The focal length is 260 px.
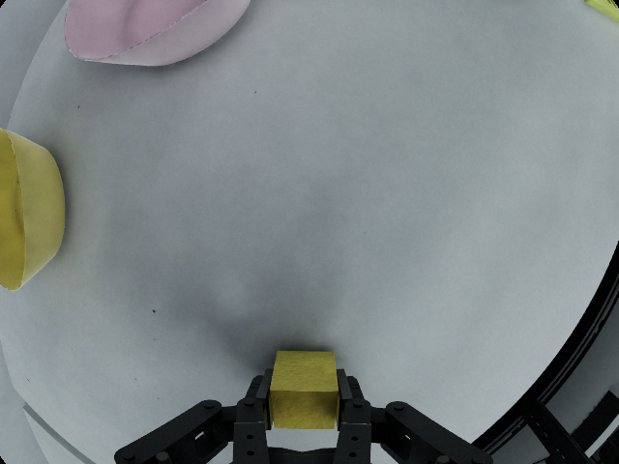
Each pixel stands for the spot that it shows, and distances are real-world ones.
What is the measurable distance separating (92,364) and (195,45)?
0.267 m

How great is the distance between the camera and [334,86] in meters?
0.122

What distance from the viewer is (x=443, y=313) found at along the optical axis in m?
0.147

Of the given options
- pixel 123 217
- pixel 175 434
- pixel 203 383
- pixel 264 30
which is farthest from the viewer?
pixel 203 383

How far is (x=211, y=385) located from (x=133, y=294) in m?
0.085

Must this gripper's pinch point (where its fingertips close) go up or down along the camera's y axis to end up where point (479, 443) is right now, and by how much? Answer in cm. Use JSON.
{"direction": "down", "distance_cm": 22.3}

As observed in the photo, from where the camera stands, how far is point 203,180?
0.431 ft

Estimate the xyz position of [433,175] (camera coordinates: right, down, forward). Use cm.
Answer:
(6.8, -3.1, 13.1)

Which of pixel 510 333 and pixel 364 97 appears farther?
pixel 510 333

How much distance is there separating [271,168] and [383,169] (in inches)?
2.27

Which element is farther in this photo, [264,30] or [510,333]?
[510,333]

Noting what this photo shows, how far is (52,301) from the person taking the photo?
0.493 feet

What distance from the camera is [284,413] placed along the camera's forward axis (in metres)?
0.119

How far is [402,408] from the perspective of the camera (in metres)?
0.094

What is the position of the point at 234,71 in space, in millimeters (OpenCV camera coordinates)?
(-40, -87, 119)

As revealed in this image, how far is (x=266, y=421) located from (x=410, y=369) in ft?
0.341

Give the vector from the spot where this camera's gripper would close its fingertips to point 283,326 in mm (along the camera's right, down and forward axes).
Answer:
(-12, -38, 8)

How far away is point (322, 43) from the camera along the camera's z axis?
0.116 meters

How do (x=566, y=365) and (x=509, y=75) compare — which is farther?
(x=566, y=365)

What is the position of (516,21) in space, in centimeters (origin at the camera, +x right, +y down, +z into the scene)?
(15.3, -15.5, 10.5)

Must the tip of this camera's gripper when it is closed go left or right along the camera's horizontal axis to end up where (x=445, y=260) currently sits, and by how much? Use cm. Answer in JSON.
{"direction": "right", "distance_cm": 8.3}

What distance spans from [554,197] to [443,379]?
15.9cm

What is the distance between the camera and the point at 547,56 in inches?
4.29

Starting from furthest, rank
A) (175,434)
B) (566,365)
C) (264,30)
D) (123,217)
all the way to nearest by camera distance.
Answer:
(566,365) > (123,217) > (264,30) > (175,434)

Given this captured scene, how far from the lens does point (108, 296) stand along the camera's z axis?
0.147 m

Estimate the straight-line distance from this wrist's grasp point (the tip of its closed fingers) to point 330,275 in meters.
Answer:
0.071

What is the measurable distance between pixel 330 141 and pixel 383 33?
0.074m
